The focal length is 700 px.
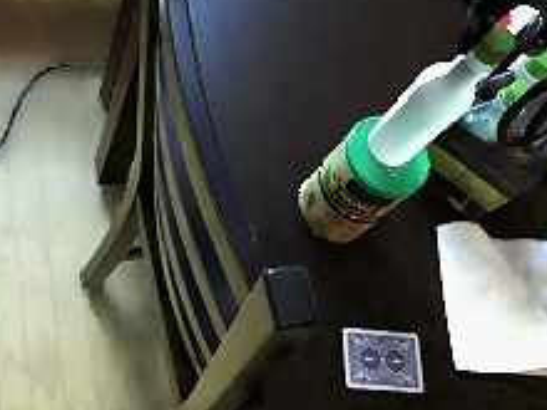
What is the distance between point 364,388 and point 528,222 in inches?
12.57

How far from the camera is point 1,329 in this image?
1316 millimetres

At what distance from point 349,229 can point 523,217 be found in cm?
26.2

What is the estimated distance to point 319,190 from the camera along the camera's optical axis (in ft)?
2.452

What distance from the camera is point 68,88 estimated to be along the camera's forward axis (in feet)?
5.271

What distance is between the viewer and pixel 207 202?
50.5 cm

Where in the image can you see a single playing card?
[369,364]

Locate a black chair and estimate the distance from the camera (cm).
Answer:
(167,212), 75.6 cm

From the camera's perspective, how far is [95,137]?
1.577 meters

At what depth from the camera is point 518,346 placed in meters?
0.812

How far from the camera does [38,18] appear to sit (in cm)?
165.8

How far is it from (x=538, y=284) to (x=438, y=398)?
0.668ft

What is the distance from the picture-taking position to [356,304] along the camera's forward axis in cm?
76.8

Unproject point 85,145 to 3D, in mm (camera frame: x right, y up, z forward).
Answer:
(-428, 133, 1560)

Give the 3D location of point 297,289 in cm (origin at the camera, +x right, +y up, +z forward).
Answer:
(1.2, -5.0, 41.0)

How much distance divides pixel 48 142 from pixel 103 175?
0.524ft
